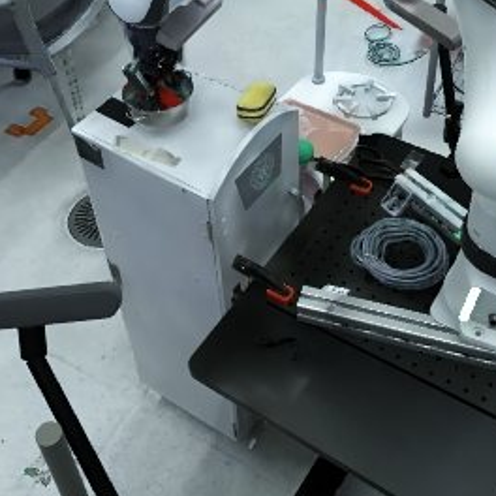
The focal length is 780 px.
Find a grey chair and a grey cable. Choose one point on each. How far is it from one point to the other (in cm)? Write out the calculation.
Grey chair: pixel (23, 12), depth ≈ 205.4 cm
Grey cable: pixel (427, 235), depth ≈ 125.4 cm
Difference across the image ≈ 101.1 cm
Depth difference = 205.4 - 125.4 = 80.0 cm
Total distance = √(difference across the image² + depth difference²) = √(101.1² + 80.0²) = 128.9 cm
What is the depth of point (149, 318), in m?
1.610
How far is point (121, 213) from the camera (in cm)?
140.9
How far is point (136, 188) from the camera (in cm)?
132.0
